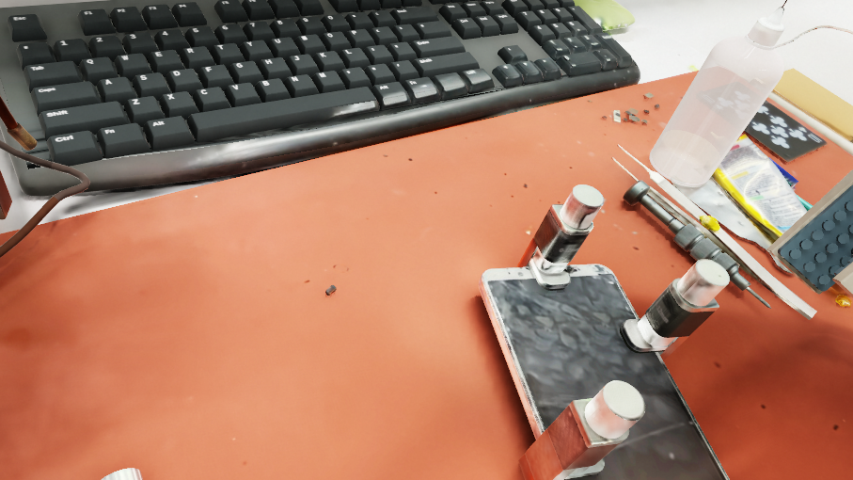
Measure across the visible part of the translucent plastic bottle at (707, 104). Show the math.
Physical size: about 4.2 cm
Endpoints: (687, 90), (743, 130)
Size in pixels = sqrt((743 - 687)^2 + (130 - 90)^2) = 69 px
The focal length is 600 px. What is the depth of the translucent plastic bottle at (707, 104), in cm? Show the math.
Distance = focal length * physical size / size in pixels = 600 * 4.2 / 69 = 36.5 cm
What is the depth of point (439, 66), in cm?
41.4
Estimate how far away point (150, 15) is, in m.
0.375
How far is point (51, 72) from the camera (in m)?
0.327
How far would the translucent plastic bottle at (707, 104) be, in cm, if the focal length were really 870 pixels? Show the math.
Distance = focal length * physical size / size in pixels = 870 * 4.2 / 69 = 53.0 cm
